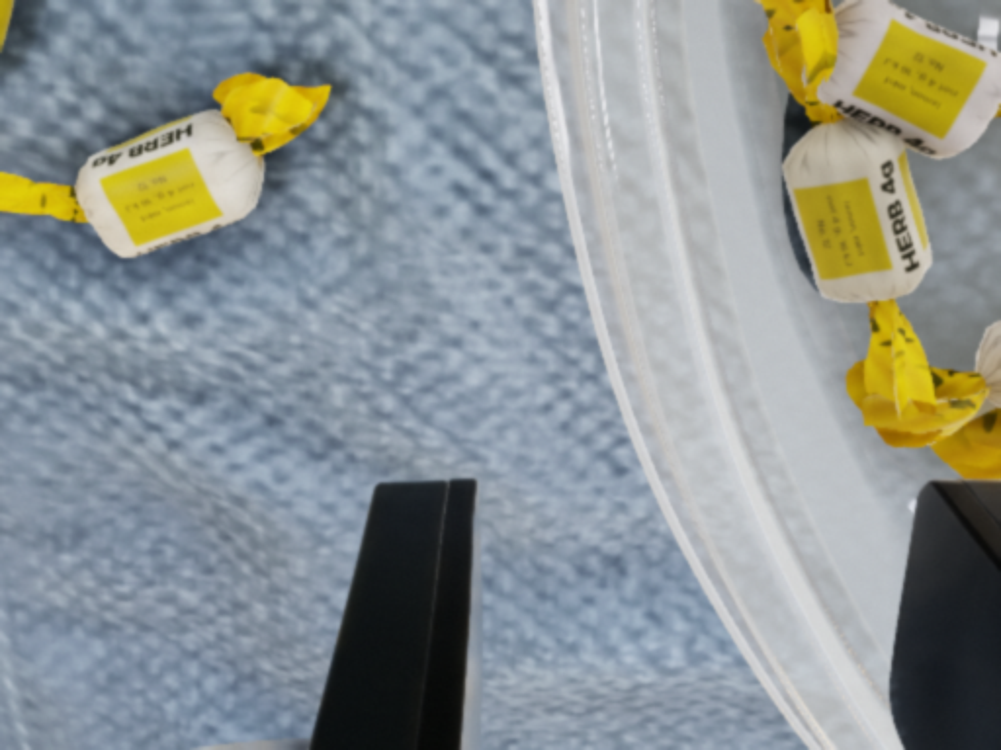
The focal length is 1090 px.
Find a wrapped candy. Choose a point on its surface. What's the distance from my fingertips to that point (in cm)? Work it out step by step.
Where the fingertips would meet: pixel (681, 591), depth ~ 8.4 cm
Wrapped candy: pixel (833, 217), depth ~ 14.7 cm
Forward = object depth - fingertip depth = 14.7 - 8.4 = 6.3 cm
Right of the fingertips ~ 3.1 cm
Down from the fingertips ~ -3.8 cm
Total distance = sqrt(forward**2 + right**2 + down**2) = sqrt(6.3**2 + 3.1**2 + (-3.8)**2) = 8.0 cm
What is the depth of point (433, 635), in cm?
6.0
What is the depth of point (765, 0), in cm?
13.8
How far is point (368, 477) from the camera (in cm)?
18.5
